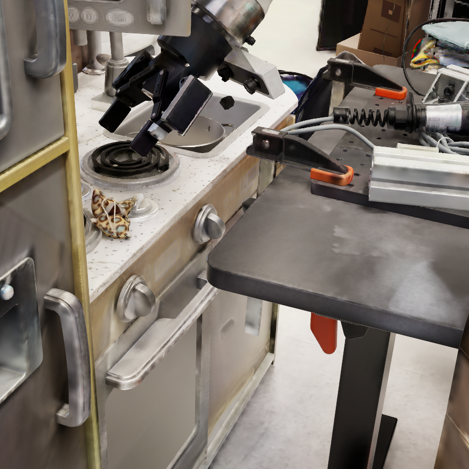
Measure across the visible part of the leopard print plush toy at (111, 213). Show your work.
Actual size ≈ 4.7 cm
Edge pixels: (110, 237), (112, 197)
Size in the image = sqrt((112 - 110)^2 + (237 - 197)^2) = 40 px
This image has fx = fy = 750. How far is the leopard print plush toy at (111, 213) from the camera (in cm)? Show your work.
Distance = focal length * actual size / size in the image = 750 * 4.7 / 40 = 88.1 cm
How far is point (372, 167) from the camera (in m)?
0.69
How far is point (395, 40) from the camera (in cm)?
245.9
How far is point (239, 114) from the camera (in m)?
1.30
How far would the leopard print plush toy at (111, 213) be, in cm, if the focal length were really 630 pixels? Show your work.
Distance = focal length * actual size / size in the image = 630 * 4.7 / 40 = 74.0 cm
